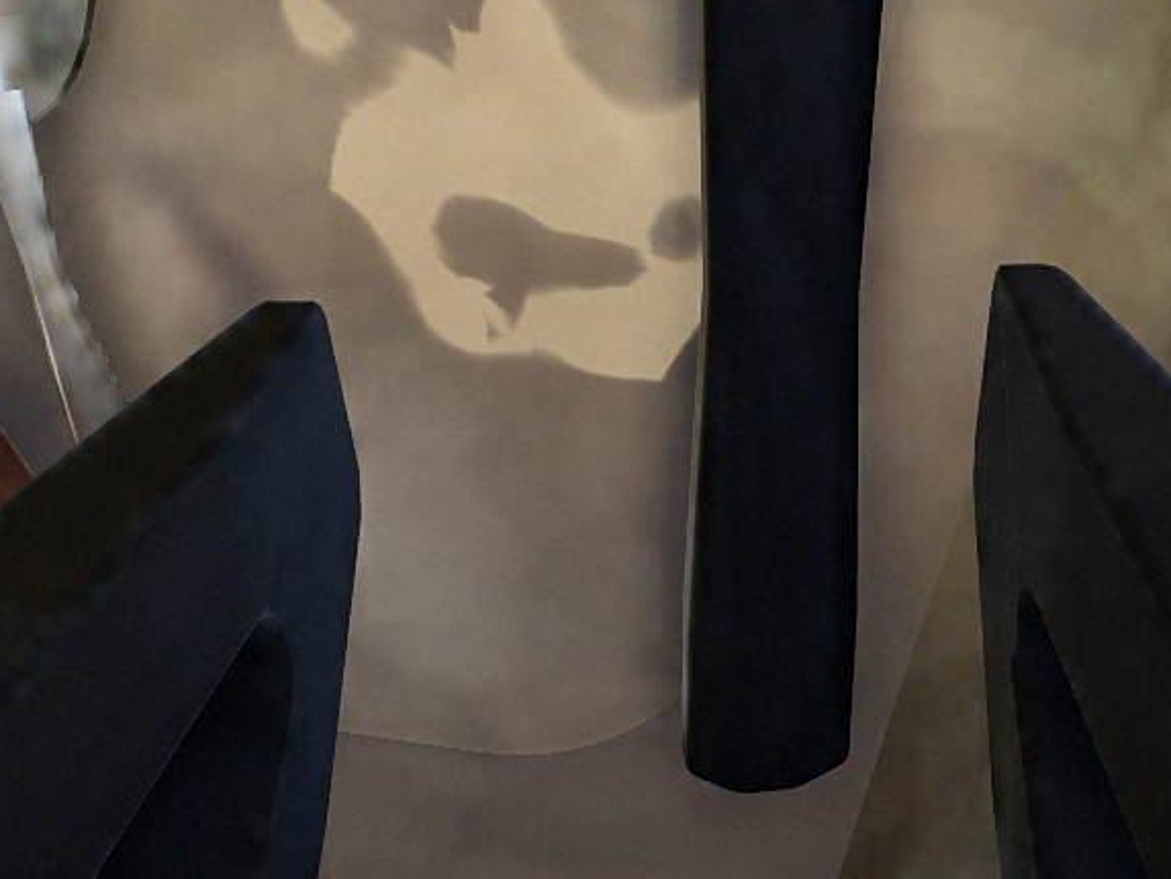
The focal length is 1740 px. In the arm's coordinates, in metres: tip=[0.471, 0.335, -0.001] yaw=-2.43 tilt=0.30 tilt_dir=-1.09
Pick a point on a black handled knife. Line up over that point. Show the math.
Black handled knife: at (751, 626)
Going straight down, the gripper lands at: (644, 9)
Error right in the picture ≈ 0.008 m
Error up in the picture ≈ -0.058 m
Picture right, in the arm's axes = (cos(yaw), sin(yaw)) = (cos(-2.43), sin(-2.43)) = (-0.757, -0.653)
Picture up, in the arm's axes = (-sin(yaw), cos(yaw)) = (0.653, -0.757)
Move = error right × picture right + error up × picture up = 0.008 × (-0.757, -0.653) + (-0.058) × (0.653, -0.757) = (-0.044, 0.039) m
Target = tip + move = (0.471, 0.335) + (-0.044, 0.039) = (0.427, 0.374) m
Length of the move = √((-0.044)² + 0.039²) = 0.059 m
Lined up before moving (within 0.02 m)? 0.059 ≥ 0.02, so no
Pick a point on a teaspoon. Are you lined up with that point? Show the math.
Teaspoon: at (17, 64)
Going straight down, the gripper lands at: (644, 9)
Error right in the picture ≈ -0.054 m
Error up in the picture ≈ -0.004 m
Picture right, in the arm's axes = (cos(yaw), sin(yaw)) = (cos(-2.43), sin(-2.43)) = (-0.757, -0.653)
Picture up, in the arm's axes = (-sin(yaw), cos(yaw)) = (0.653, -0.757)
Move = error right × picture right + error up × picture up = -0.054 × (-0.757, -0.653) + (-0.004) × (0.653, -0.757) = (0.038, 0.038) m
Target = tip + move = (0.471, 0.335) + (0.038, 0.038) = (0.509, 0.373) m
Length of the move = √(0.038² + 0.038²) = 0.054 m
Lined up (within 0.02 m)? 0.054 ≥ 0.02, so no
